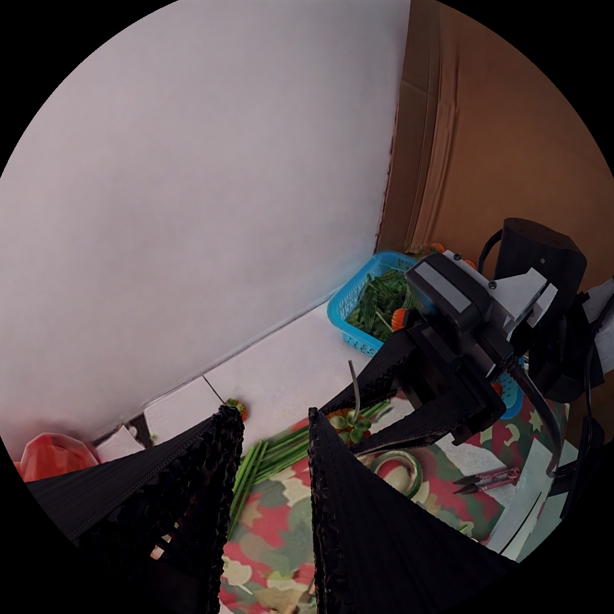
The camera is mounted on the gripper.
Depth estimate for the green tape roll near (x=408, y=457), please. (Unit: inches) -> 7.5 in
Depth estimate for the thin green stick near (x=234, y=524), please. (Unit: inches) -> 5.8 in
Depth estimate for pixel (x=532, y=346), please. (Unit: inches) -> 5.5 in
Depth estimate for pixel (x=451, y=283), please. (Unit: inches) -> 3.2 in
